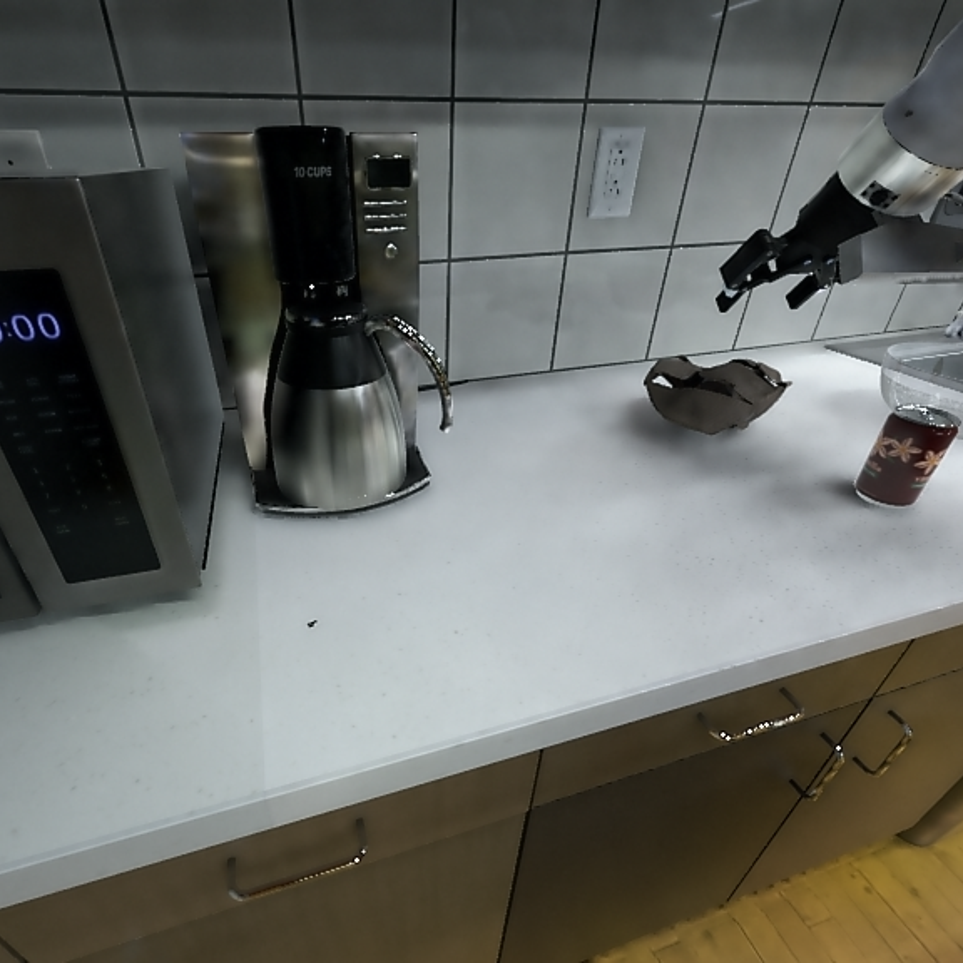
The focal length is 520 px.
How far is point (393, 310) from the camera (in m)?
0.568
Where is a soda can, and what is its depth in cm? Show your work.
Location: (900, 442)
Edge pixels: (880, 506), (931, 407)
Size in pixels = sqrt((931 - 880)^2 + (506 - 407)^2) = 111 px
Physical size: about 11.5 cm
Distance from the camera = focal length * physical size / size in pixels = 520 * 11.5 / 111 = 53.9 cm
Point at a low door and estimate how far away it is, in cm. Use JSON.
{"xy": [674, 815], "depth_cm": 62.2}
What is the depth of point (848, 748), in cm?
67.0
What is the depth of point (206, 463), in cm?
57.1
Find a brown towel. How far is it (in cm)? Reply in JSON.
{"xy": [739, 385], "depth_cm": 66.7}
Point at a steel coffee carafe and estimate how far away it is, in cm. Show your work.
Location: (321, 407)
Edge pixels: (361, 303), (361, 506)
Size in pixels = 506 - 303 = 203 px
Physical size: about 21.1 cm
Distance from the camera = focal length * physical size / size in pixels = 520 * 21.1 / 203 = 54.0 cm
